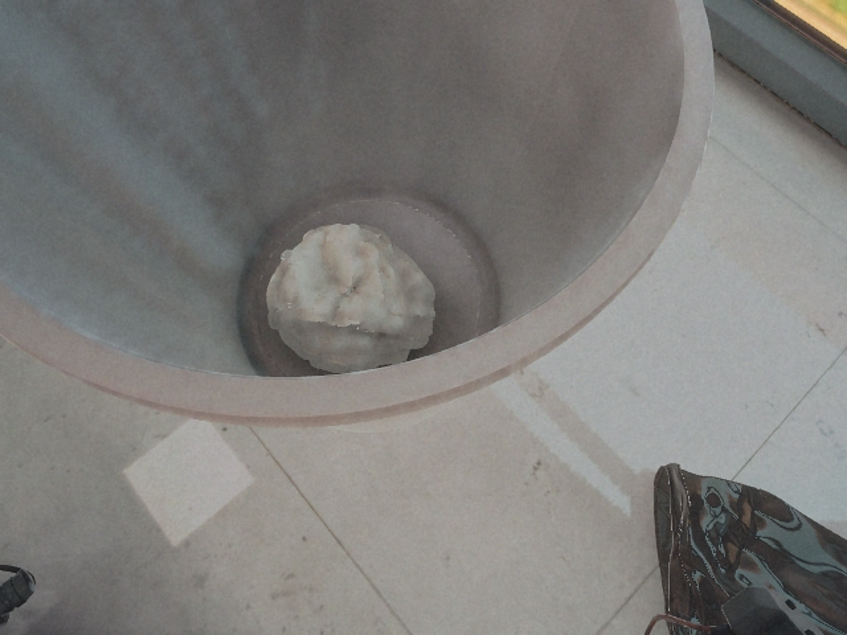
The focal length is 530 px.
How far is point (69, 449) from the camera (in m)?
0.643
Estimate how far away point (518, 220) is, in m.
0.316
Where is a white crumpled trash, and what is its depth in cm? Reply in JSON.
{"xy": [326, 303], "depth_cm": 27.0}
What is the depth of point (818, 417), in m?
0.679
